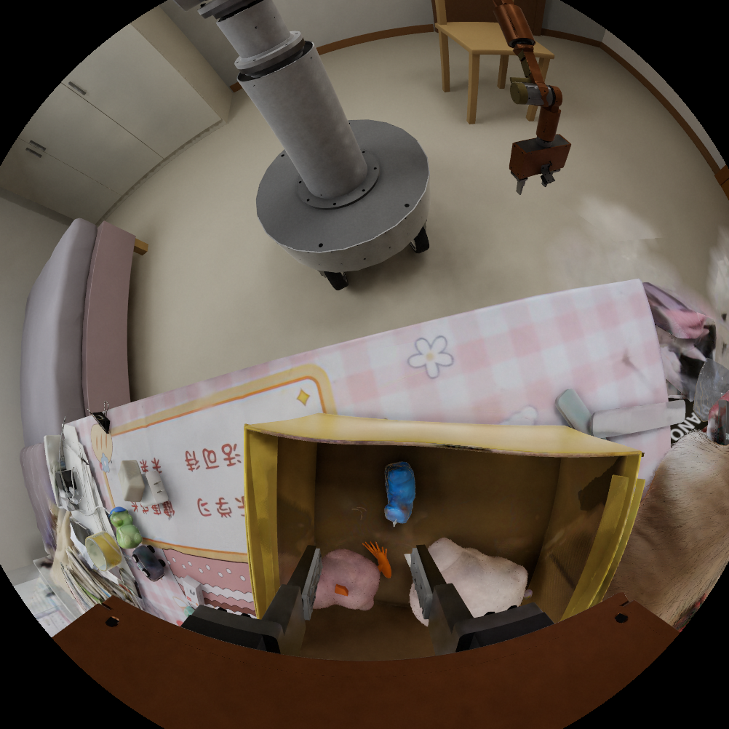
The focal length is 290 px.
How far would I have to move to get from point <148, 444> to the green toy at pixel <125, 521> in a straight line? Report lengths in cm. Round it.
=> Around 17 centimetres.
If you measured from the camera, how much farther would the green toy at pixel <125, 521> be than the pink plush chick at pixel <338, 582>? Report lengths in cm. Round it.
=> Around 12 centimetres.
Is point <362, 574> less than 9.3 centimetres from the camera?
=> No.
What distance separates the pale grey bar at pixel <650, 413> from the camera? Report lengths in cm. Round it.
=> Around 18 centimetres.
Need depth of point <196, 503> from the camera. Report lengths in cm. Round it.
=> Around 29 centimetres.
Estimate the distance from the camera to point <345, 424>. Report lengths in cm. Round it.
=> Around 21 centimetres.
